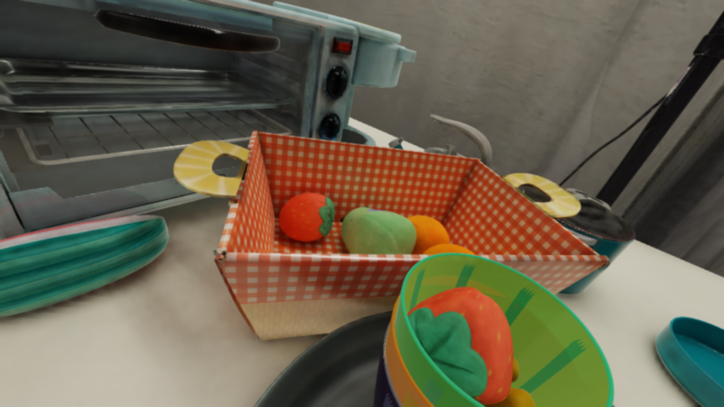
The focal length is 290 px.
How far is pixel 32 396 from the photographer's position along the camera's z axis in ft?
0.520

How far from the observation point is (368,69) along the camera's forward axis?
14.83 inches

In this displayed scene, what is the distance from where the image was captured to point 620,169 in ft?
1.573

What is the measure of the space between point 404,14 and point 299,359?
3.713ft

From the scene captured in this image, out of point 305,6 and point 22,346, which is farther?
point 305,6

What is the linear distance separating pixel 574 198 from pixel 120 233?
1.255 ft

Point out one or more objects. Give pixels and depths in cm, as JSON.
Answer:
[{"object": "strawberry plush toy", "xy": [305, 208], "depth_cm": 27.9}, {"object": "toy watermelon slice", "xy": [32, 256], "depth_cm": 17.9}, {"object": "purple cup", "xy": [389, 399], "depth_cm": 11.6}]

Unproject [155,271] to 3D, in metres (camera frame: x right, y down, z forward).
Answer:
(-0.172, 0.057, 0.242)

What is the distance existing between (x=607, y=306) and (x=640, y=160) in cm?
28.1

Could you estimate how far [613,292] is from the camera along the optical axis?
34.9cm

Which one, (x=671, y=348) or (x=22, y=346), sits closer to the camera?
(x=22, y=346)

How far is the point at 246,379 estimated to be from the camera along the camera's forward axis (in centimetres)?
18.8

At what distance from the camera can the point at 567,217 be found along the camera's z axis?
0.256 m

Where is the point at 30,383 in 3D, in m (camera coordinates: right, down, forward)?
(-0.186, 0.101, 0.163)

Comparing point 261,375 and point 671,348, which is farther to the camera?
point 671,348

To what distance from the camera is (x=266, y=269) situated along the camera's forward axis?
150 mm

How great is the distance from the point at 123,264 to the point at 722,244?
1268mm

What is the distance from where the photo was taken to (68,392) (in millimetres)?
163
